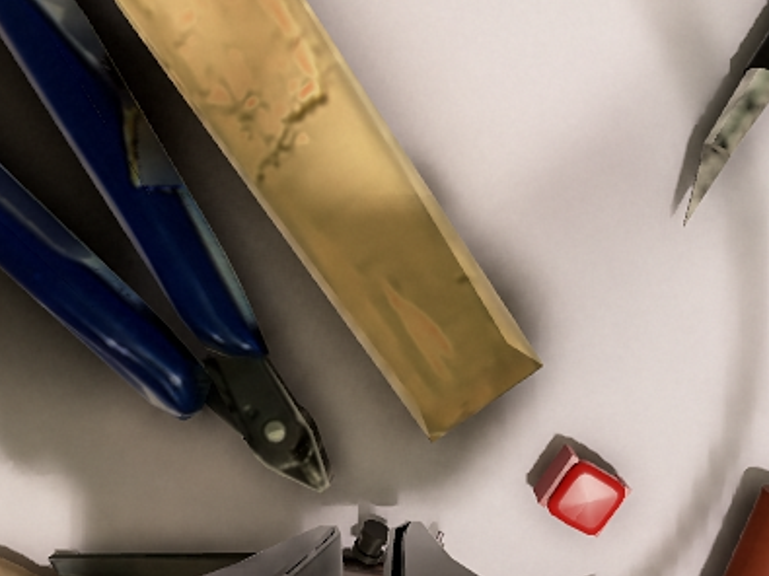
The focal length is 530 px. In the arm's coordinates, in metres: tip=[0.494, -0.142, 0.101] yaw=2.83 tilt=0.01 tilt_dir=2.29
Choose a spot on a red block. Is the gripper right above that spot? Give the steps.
Red block: at (583, 483)
Spot straight below the gripper: (383, 510)
Offset right in the image ≈ 0.045 m
Offset up in the image ≈ 0.013 m
Image right, in the arm's axes = (cos(yaw), sin(yaw)) = (cos(2.83), sin(2.83)) = (-0.952, 0.307)
Image up, in the arm's axes = (-sin(yaw), cos(yaw)) = (-0.307, -0.952)
Move = offset right * image right + offset up * image up = 0.045 * (-0.952, 0.307) + 0.013 * (-0.307, -0.952) = (-0.047, 0.001) m
Goal = tip + move = (0.494, -0.142) + (-0.047, 0.001) = (0.447, -0.141) m
Length of the move = sqrt((-0.047)^2 + 0.001^2) = 0.047 m
Lined up (within 0.02 m)? 0.047 >= 0.02, so no
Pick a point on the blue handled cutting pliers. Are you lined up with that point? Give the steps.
Blue handled cutting pliers: at (261, 396)
Spot straight below the gripper: (383, 510)
Offset right in the image ≈ -0.027 m
Offset up in the image ≈ 0.031 m
Image right, in the arm's axes = (cos(yaw), sin(yaw)) = (cos(2.83), sin(2.83)) = (-0.952, 0.307)
Image up, in the arm's axes = (-sin(yaw), cos(yaw)) = (-0.307, -0.952)
Move = offset right * image right + offset up * image up = -0.027 * (-0.952, 0.307) + 0.031 * (-0.307, -0.952) = (0.016, -0.038) m
Goal = tip + move = (0.494, -0.142) + (0.016, -0.038) = (0.510, -0.180) m
Length of the move = sqrt(0.016^2 + (-0.038)^2) = 0.041 m
Lined up (within 0.02 m)? 0.041 >= 0.02, so no
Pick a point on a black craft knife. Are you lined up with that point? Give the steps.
Black craft knife: at (758, 92)
Spot straight below the gripper: (383, 510)
Offset right in the image ≈ 0.076 m
Offset up in the image ≈ 0.095 m
Image right, in the arm's axes = (cos(yaw), sin(yaw)) = (cos(2.83), sin(2.83)) = (-0.952, 0.307)
Image up, in the arm's axes = (-sin(yaw), cos(yaw)) = (-0.307, -0.952)
Move = offset right * image right + offset up * image up = 0.076 * (-0.952, 0.307) + 0.095 * (-0.307, -0.952) = (-0.102, -0.067) m
Goal = tip + move = (0.494, -0.142) + (-0.102, -0.067) = (0.392, -0.209) m
Length of the move = sqrt((-0.102)^2 + (-0.067)^2) = 0.122 m
Lined up (within 0.02 m)? 0.122 >= 0.02, so no
